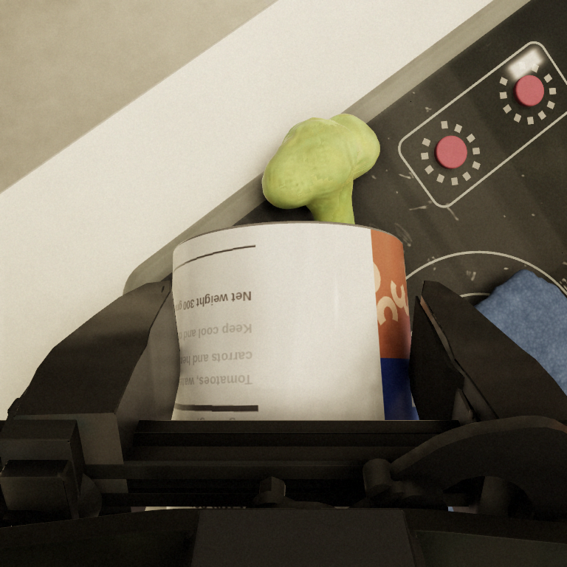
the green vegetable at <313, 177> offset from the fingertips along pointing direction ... 4 cm
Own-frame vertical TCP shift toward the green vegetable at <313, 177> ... Up
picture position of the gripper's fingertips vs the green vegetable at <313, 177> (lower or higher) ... Lower
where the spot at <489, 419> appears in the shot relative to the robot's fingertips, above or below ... Below
